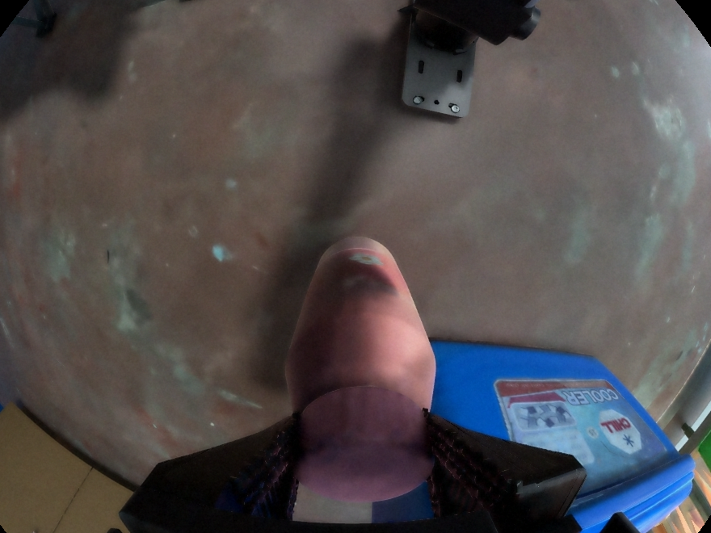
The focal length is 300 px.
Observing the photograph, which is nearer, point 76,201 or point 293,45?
point 293,45

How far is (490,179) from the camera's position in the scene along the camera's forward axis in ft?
0.989

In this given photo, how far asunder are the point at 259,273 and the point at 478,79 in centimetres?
34.2

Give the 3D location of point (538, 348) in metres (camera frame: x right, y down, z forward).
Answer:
(0.269, 0.117, 0.363)

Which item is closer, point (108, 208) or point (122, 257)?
point (108, 208)

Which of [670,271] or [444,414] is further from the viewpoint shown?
[670,271]

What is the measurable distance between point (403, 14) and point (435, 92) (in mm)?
108

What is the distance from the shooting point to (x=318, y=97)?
10.88 inches

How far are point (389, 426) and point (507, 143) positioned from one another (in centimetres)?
32.3

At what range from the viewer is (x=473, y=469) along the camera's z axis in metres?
0.059

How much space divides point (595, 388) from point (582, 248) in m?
0.191

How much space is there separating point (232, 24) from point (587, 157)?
0.464m

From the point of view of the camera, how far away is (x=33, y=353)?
17.19 inches

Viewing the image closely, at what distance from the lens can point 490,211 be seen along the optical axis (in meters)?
0.314

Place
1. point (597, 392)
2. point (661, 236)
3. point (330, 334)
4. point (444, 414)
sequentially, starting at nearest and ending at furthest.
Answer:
point (330, 334) → point (444, 414) → point (597, 392) → point (661, 236)

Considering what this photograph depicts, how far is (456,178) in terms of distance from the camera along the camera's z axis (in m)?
0.303

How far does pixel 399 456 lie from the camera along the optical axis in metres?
0.083

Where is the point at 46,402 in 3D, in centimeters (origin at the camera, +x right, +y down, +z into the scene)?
(-104.6, 44.0, 51.7)

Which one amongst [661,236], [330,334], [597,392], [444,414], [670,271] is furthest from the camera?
[670,271]

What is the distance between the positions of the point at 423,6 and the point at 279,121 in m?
0.192

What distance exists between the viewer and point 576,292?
1.135 feet

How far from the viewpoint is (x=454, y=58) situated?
23.7 cm

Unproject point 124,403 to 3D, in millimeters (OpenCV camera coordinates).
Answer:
(-507, 292, 454)
